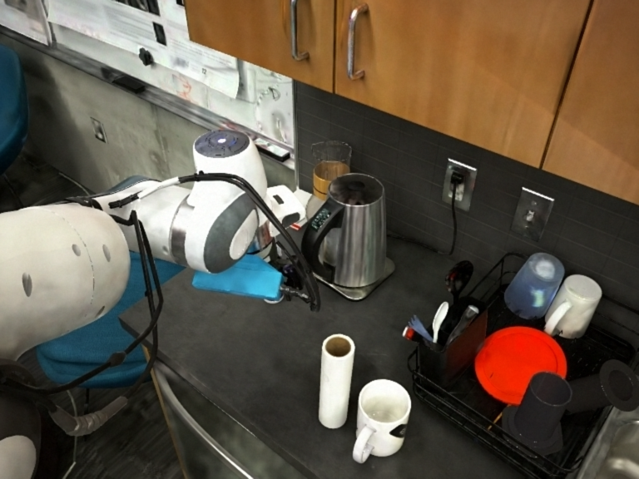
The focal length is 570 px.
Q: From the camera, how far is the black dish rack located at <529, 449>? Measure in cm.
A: roughly 86.1 centimeters
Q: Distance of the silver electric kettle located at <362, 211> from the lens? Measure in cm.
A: roughly 113.9 centimeters
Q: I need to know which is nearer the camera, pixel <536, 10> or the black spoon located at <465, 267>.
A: pixel <536, 10>
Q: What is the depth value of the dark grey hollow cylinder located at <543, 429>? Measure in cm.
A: roughly 90.1 centimeters
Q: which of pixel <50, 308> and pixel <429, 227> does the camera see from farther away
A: pixel <429, 227>
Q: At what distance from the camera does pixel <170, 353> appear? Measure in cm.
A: roughly 114.7 centimeters
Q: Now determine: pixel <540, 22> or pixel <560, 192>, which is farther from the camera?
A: pixel <560, 192>
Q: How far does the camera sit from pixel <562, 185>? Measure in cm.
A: roughly 107.2 centimeters
